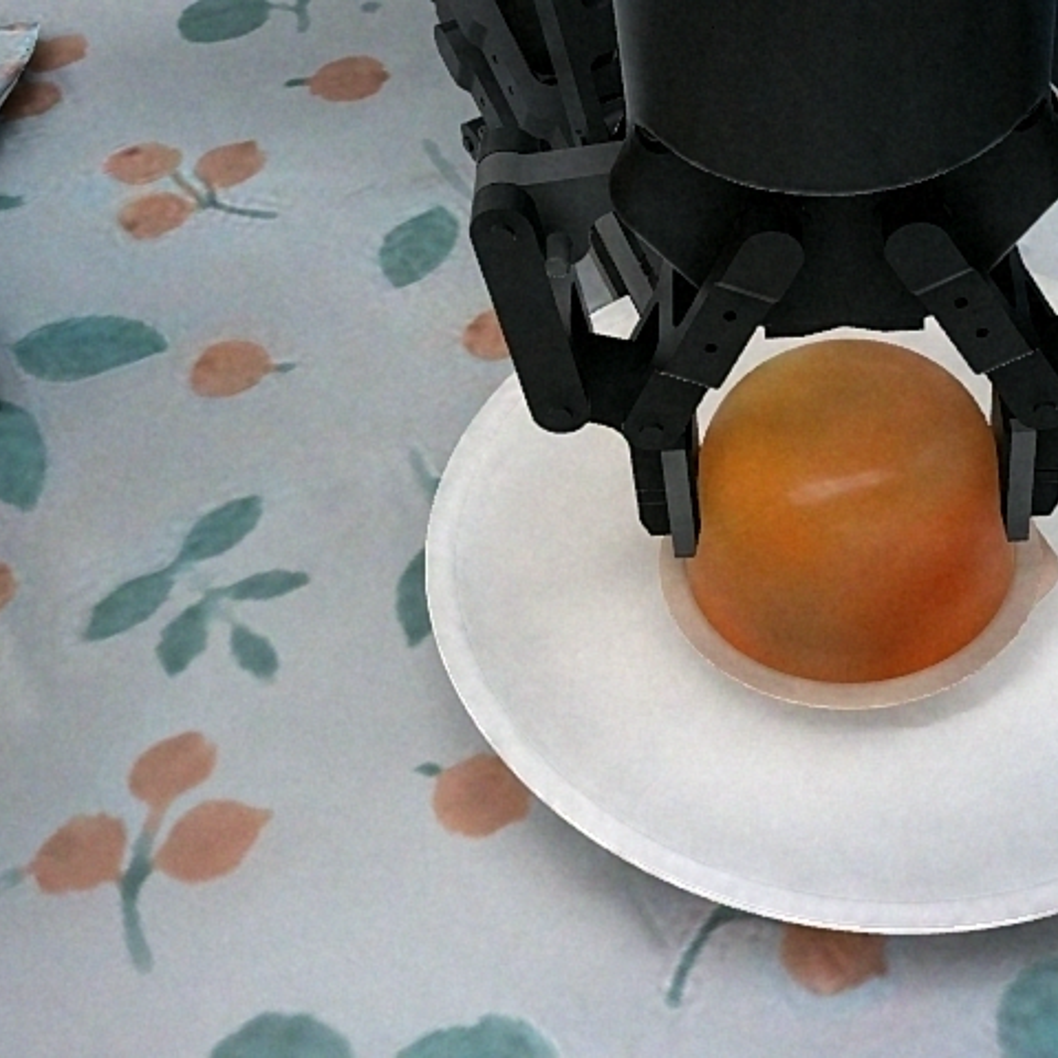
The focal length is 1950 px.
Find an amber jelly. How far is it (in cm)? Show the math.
Location: (805, 530)
Opposite edges: (794, 703), (933, 361)
Size in pixels = √((933 - 794)² + (703 - 361)²) = 369 px
True size ≈ 7.9 cm
Distance from the camera = focal length × true size / size in pixels = 1950 × 7.9 / 369 = 41.7 cm
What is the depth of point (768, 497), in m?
0.399
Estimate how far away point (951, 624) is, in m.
0.414
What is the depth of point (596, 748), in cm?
41.9
